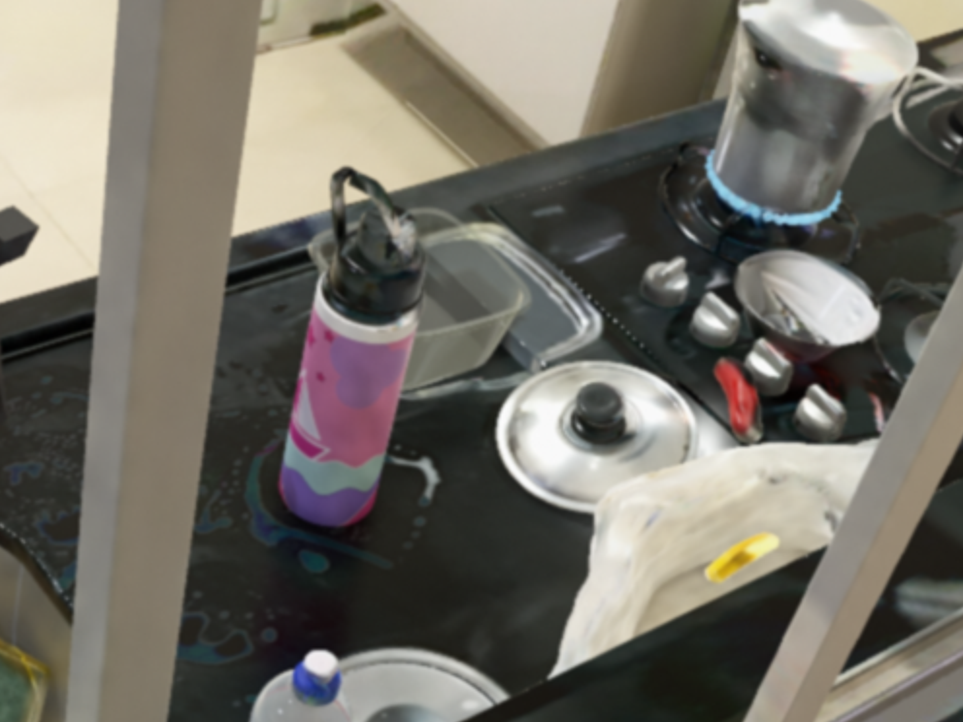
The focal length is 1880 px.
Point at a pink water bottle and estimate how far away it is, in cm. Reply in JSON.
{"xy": [346, 360], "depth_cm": 125.4}
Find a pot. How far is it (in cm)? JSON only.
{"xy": [771, 154], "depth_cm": 161.0}
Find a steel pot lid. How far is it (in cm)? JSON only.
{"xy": [597, 431], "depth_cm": 143.5}
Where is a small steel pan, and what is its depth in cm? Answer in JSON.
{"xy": [804, 319], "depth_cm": 160.6}
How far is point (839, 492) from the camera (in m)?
1.237
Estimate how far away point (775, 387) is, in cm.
152.4
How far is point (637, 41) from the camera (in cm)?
295.7
